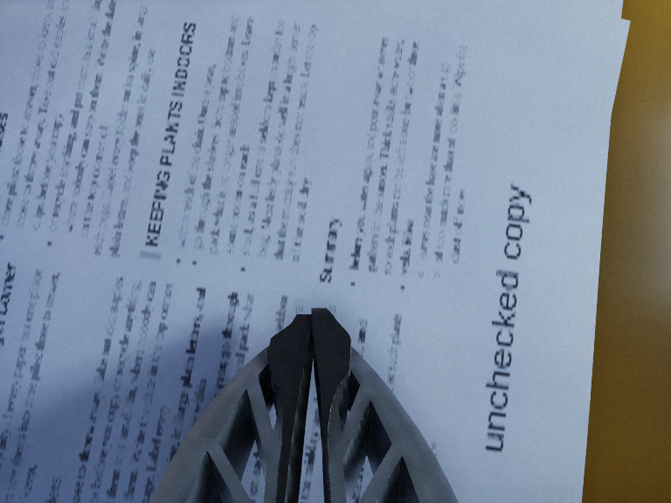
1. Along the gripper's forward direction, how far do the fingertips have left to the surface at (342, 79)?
Close to 65 mm.
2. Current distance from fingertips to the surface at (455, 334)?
42 mm.
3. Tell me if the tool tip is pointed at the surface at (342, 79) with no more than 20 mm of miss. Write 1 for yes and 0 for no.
0
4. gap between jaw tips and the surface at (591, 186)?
roughly 89 mm
